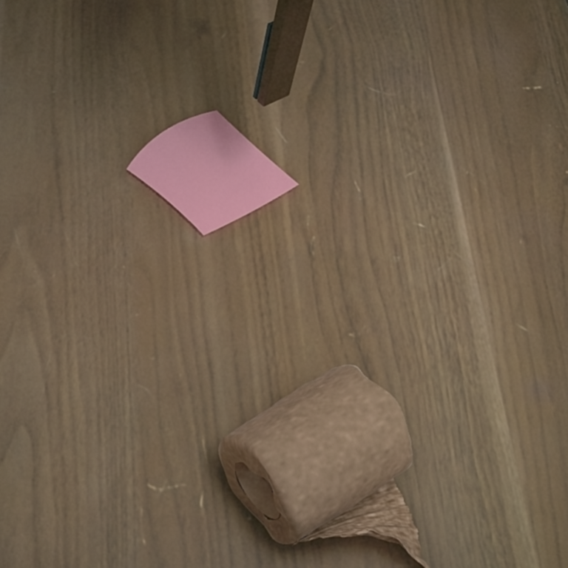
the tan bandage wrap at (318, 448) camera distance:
59.1 centimetres
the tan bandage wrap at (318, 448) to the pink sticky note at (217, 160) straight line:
23.7 centimetres
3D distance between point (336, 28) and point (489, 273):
21.6 centimetres
